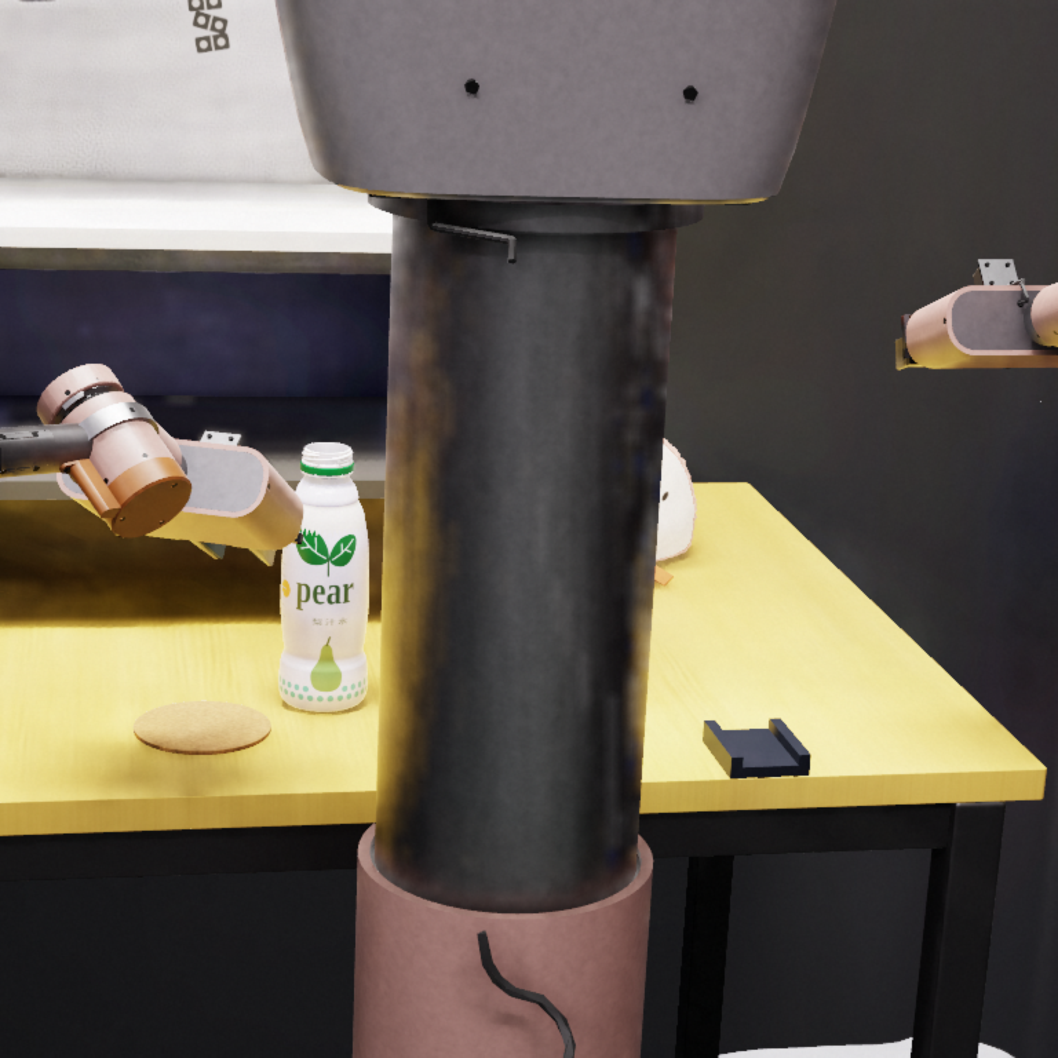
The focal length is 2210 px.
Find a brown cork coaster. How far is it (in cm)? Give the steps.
Pixel: (222, 734)
Opposite edges: (133, 728), (271, 728)
Size in pixels = 271 - 133 = 138 px
True size ~ 10.0 cm
Depth = focal length * true size / size in pixels = 2210 * 10.0 / 138 = 160.1 cm
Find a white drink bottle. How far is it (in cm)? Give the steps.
Pixel: (310, 608)
Opposite edges: (322, 711), (327, 442)
Size in pixels = sqrt((327 - 322)**2 + (711 - 442)**2) = 269 px
True size ~ 20.4 cm
Depth = focal length * true size / size in pixels = 2210 * 20.4 / 269 = 167.6 cm
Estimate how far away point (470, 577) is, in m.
1.20
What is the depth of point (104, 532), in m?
2.11
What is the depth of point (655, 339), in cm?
119.7
